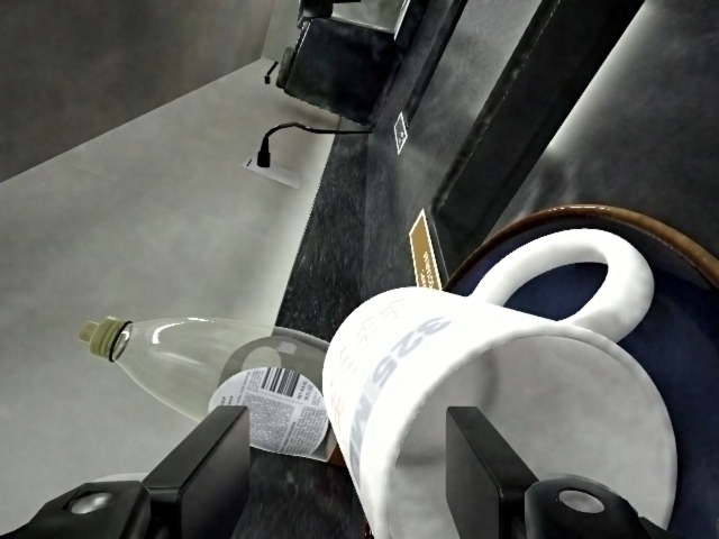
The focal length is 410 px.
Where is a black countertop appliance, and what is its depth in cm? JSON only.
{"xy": [328, 48], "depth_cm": 105.5}
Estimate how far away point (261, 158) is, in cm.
78.9
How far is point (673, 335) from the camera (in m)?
0.119
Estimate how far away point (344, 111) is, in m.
1.137
